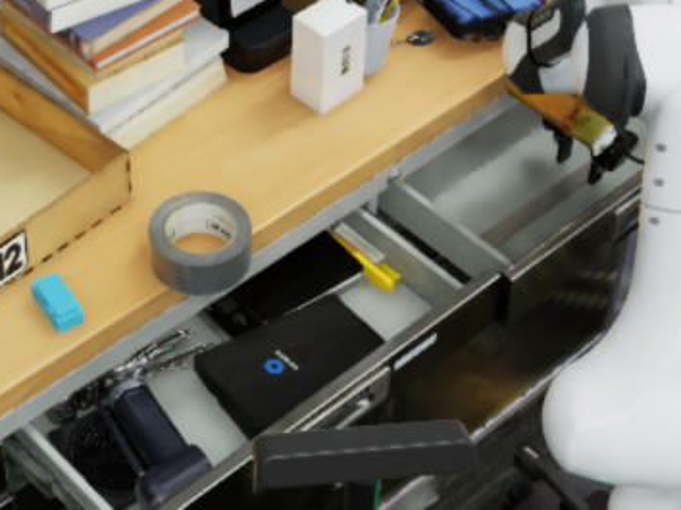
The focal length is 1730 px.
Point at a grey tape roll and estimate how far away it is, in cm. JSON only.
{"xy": [168, 216], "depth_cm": 191.4}
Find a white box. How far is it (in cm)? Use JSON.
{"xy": [341, 74], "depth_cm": 209.6}
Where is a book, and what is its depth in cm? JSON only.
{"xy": [158, 114], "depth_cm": 208.9}
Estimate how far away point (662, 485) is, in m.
1.497
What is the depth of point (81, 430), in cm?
192.8
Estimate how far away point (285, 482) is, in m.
1.354
